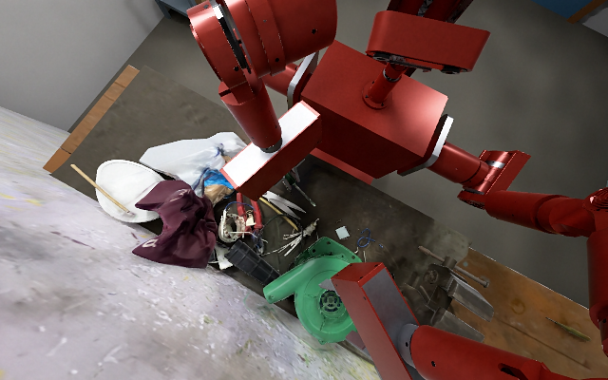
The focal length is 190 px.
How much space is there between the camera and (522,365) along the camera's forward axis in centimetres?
11.6

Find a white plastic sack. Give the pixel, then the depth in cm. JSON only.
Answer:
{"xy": [196, 158], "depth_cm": 51.9}

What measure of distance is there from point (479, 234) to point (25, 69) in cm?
306.1

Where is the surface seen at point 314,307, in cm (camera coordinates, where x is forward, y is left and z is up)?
(40.4, -2.4, -25.5)

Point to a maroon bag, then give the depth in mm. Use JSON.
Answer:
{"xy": [197, 224], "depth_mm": 470}

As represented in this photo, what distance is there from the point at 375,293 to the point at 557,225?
32.6cm

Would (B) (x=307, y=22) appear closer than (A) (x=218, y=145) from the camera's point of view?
Yes

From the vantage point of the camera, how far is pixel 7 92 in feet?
3.34

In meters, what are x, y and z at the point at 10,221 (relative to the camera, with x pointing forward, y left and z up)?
(0.323, 0.510, -0.055)

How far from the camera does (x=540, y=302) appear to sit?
1.914 ft

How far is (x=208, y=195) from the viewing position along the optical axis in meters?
0.52

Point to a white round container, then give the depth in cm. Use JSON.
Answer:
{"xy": [125, 192], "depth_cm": 50.8}

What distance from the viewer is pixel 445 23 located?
23.2cm

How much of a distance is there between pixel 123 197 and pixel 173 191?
161mm

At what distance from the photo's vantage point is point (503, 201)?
0.38 metres

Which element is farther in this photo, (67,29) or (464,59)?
(67,29)

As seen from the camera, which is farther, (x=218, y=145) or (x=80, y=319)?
(x=218, y=145)

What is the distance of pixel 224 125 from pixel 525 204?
76.6 cm

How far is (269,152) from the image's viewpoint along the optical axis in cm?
26.1

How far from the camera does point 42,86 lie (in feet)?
3.67

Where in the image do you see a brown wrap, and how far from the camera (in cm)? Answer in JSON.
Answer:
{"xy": [213, 191], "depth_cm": 53.0}
